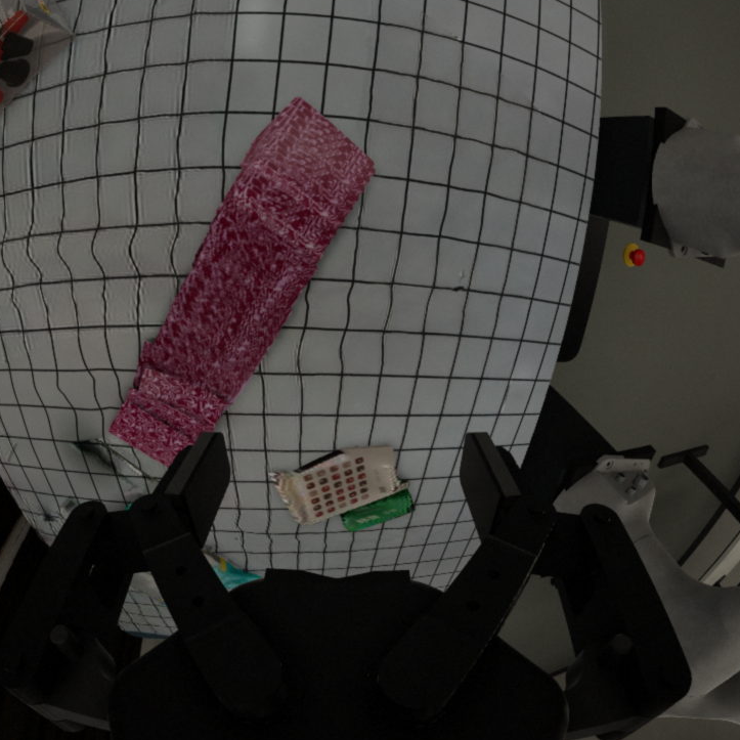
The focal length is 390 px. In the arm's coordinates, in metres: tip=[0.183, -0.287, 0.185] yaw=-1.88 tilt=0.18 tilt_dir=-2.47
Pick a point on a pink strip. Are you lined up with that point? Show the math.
Pink strip: at (314, 181)
Spot straight below the gripper: (312, 285)
Error right in the picture ≈ 0.004 m
Error up in the picture ≈ 0.090 m
Picture right, in the arm's axes = (cos(yaw), sin(yaw)) = (cos(-1.88), sin(-1.88)) = (-0.304, -0.953)
Picture up, in the arm's axes = (-sin(yaw), cos(yaw)) = (0.953, -0.304)
Move = error right × picture right + error up × picture up = 0.004 × (-0.304, -0.953) + 0.090 × (0.953, -0.304) = (0.085, -0.031) m
Goal = tip + move = (0.183, -0.287) + (0.085, -0.031) = (0.268, -0.318) m
Distance to move = √(0.085² + (-0.031)²) = 0.090 m
Lined up (within 0.02 m)? 0.090 ≥ 0.02, so no
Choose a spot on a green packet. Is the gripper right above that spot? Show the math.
Green packet: at (399, 508)
Spot straight below the gripper: (312, 285)
Error right in the picture ≈ 0.098 m
Error up in the picture ≈ -0.295 m
Picture right, in the arm's axes = (cos(yaw), sin(yaw)) = (cos(-1.88), sin(-1.88)) = (-0.304, -0.953)
Picture up, in the arm's axes = (-sin(yaw), cos(yaw)) = (0.953, -0.304)
Move = error right × picture right + error up × picture up = 0.098 × (-0.304, -0.953) + (-0.295) × (0.953, -0.304) = (-0.311, -0.004) m
Goal = tip + move = (0.183, -0.287) + (-0.311, -0.004) = (-0.128, -0.291) m
Distance to move = √((-0.311)² + (-0.004)²) = 0.311 m
Lined up (within 0.02 m)? 0.311 ≥ 0.02, so no
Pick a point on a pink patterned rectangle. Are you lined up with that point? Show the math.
Pink patterned rectangle: at (150, 404)
Spot straight below the gripper: (312, 285)
Error right in the picture ≈ -0.172 m
Error up in the picture ≈ -0.108 m
Picture right, in the arm's axes = (cos(yaw), sin(yaw)) = (cos(-1.88), sin(-1.88)) = (-0.304, -0.953)
Picture up, in the arm's axes = (-sin(yaw), cos(yaw)) = (0.953, -0.304)
Move = error right × picture right + error up × picture up = -0.172 × (-0.304, -0.953) + (-0.108) × (0.953, -0.304) = (-0.051, 0.197) m
Goal = tip + move = (0.183, -0.287) + (-0.051, 0.197) = (0.132, -0.090) m
Distance to move = √((-0.051)² + 0.197²) = 0.203 m
Lined up (within 0.02 m)? 0.203 ≥ 0.02, so no
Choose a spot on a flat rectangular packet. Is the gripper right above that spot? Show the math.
Flat rectangular packet: at (305, 495)
Spot straight below the gripper: (312, 285)
Error right in the picture ≈ -0.022 m
Error up in the picture ≈ -0.251 m
Picture right, in the arm's axes = (cos(yaw), sin(yaw)) = (cos(-1.88), sin(-1.88)) = (-0.304, -0.953)
Picture up, in the arm's axes = (-sin(yaw), cos(yaw)) = (0.953, -0.304)
Move = error right × picture right + error up × picture up = -0.022 × (-0.304, -0.953) + (-0.251) × (0.953, -0.304) = (-0.233, 0.097) m
Goal = tip + move = (0.183, -0.287) + (-0.233, 0.097) = (-0.050, -0.190) m
Distance to move = √((-0.233)² + 0.097²) = 0.252 m
Lined up (within 0.02 m)? 0.252 ≥ 0.02, so no
